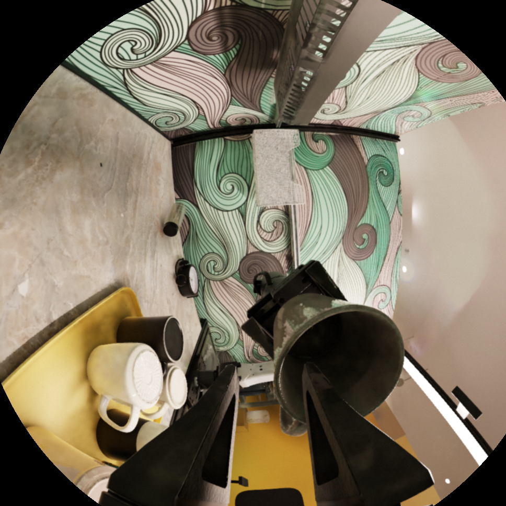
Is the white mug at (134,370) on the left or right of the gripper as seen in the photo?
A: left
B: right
A
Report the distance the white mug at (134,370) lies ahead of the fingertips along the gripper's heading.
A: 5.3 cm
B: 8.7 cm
A
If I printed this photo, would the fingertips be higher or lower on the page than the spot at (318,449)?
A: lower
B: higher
B
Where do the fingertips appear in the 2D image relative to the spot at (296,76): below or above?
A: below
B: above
A
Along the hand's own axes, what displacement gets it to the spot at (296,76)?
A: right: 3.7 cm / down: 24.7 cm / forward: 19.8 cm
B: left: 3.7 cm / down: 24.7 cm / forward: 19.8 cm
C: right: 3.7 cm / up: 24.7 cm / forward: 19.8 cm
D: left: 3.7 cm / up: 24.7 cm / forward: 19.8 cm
C
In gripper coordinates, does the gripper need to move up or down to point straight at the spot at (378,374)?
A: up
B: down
B
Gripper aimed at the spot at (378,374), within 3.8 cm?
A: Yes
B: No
B
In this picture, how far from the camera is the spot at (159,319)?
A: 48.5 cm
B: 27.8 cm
B
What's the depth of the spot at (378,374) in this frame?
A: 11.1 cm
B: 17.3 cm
A
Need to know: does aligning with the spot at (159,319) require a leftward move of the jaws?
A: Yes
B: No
A
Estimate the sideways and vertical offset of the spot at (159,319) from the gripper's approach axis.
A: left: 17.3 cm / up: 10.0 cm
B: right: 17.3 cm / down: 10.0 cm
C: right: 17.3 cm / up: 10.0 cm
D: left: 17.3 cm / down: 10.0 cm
D
